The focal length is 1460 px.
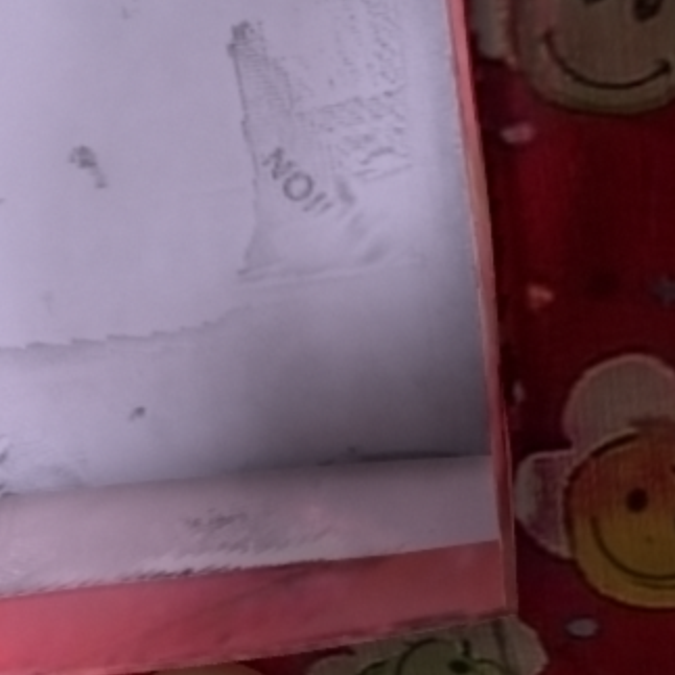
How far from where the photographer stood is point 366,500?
0.20 metres

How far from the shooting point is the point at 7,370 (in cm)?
20.9

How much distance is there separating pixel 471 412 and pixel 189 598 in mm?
45

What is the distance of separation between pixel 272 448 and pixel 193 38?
6.1 cm

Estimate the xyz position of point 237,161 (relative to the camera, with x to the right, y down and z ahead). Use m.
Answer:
(-0.013, -0.023, 0.190)

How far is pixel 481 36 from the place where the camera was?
0.596ft

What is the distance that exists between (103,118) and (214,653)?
0.07 meters

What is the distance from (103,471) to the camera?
216mm

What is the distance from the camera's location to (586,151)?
191 mm

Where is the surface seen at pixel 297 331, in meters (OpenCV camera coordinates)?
(-0.005, -0.001, 0.201)

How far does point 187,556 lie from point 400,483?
3.0 cm

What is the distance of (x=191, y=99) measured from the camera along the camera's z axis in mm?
187

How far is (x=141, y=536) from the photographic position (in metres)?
0.21

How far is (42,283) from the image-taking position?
202 mm

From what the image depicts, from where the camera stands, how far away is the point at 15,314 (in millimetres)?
205

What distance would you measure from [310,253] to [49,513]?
55 millimetres

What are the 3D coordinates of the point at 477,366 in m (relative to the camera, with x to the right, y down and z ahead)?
(0.019, 0.004, 0.201)
